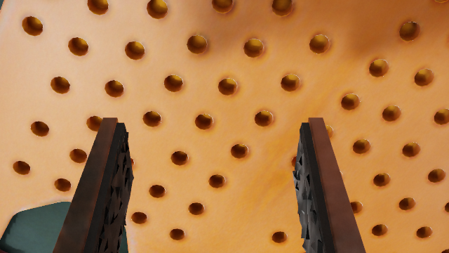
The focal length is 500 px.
How far apart are the fingertips and pixel column 4, row 154?
11.3 cm.
What's the lateral misalignment of pixel column 111, row 101 relative to the jaws?
4.2 cm left.
Fingertips to pixel column 214, row 145, what's the distance?
6.4 cm.
After a 2 cm push forward along its pointing axis, is the end effector still shy of pixel column 111, row 101? Yes or no?
Yes.
